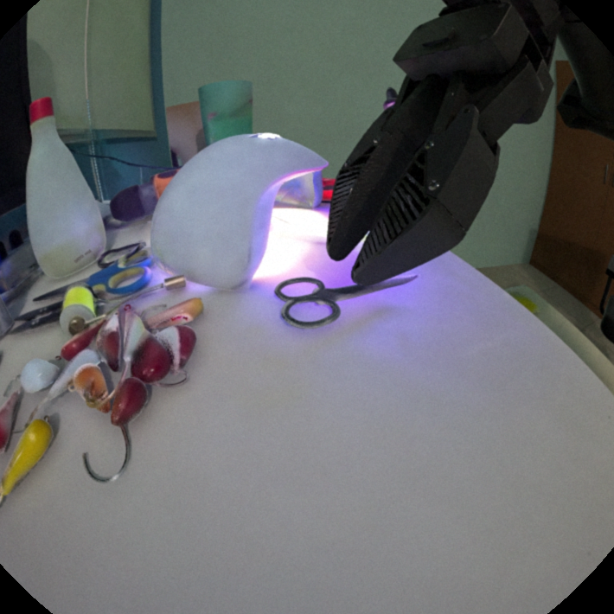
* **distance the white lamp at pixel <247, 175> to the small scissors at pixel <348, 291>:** 3.9 inches
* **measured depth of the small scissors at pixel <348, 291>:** 6.0 inches
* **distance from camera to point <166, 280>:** 6.3 inches
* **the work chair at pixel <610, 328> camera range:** 23.4 inches
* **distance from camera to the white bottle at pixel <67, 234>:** 6.9 inches
